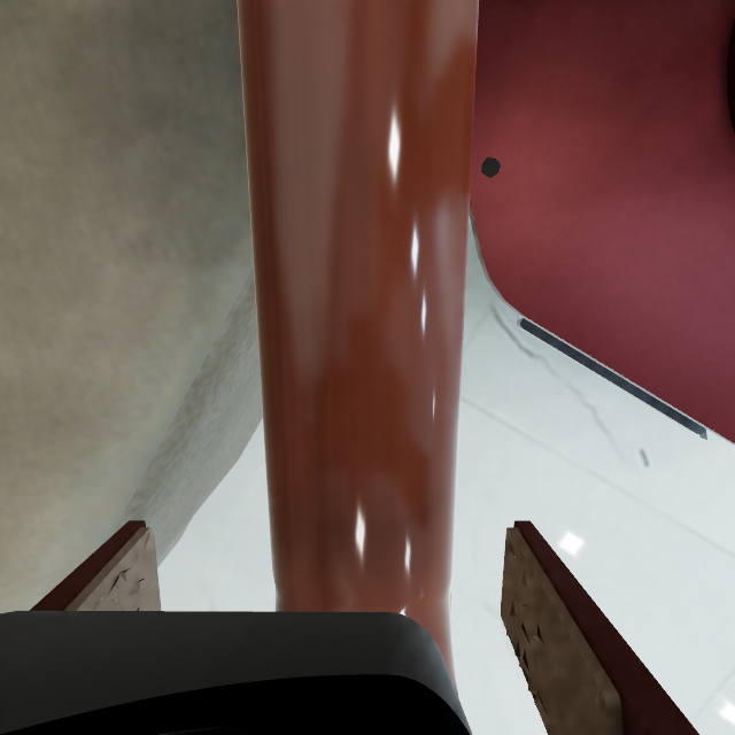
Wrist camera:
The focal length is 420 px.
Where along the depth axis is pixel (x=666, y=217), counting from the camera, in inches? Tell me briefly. Pixel (x=666, y=217) is at a depth of 12.0 in.
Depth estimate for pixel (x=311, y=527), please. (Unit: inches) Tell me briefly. From the lens, pixel (x=311, y=527) is about 4.2 in away.
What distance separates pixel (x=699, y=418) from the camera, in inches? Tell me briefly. The distance from the camera to pixel (x=699, y=418) is 12.9 in.
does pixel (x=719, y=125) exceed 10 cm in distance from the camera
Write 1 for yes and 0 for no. 1
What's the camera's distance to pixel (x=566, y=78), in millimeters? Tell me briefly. From the lens, pixel (x=566, y=78) is about 291 mm away.
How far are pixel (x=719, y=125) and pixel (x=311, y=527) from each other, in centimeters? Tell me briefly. Going straight from pixel (x=719, y=125) to pixel (x=311, y=527) covers 38.1 cm.
